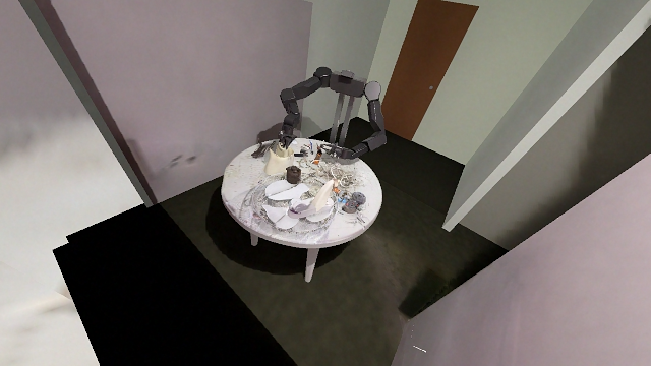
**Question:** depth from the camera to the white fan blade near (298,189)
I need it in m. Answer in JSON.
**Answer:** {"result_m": 1.26}

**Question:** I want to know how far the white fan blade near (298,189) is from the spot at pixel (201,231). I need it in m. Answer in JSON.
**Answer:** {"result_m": 1.17}

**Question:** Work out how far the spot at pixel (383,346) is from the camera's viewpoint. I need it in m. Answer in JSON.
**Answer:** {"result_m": 1.40}

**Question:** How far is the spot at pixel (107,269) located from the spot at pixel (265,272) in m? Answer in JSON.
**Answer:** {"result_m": 1.13}

